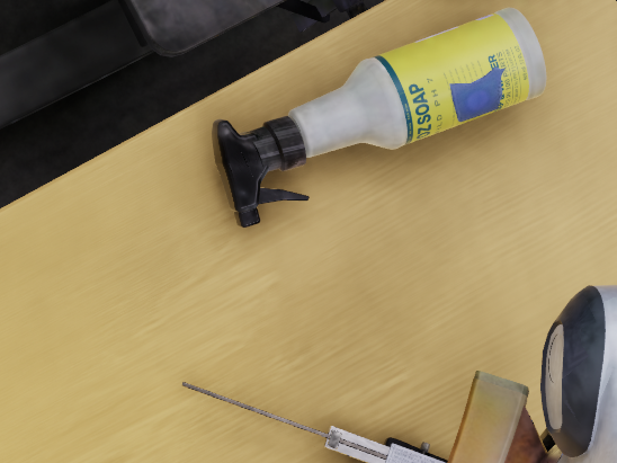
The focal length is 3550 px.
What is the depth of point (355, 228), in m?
2.599
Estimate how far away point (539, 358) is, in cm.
261.4
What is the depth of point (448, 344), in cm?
260.4
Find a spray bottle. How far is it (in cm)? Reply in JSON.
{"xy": [418, 71], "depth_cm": 254.6}
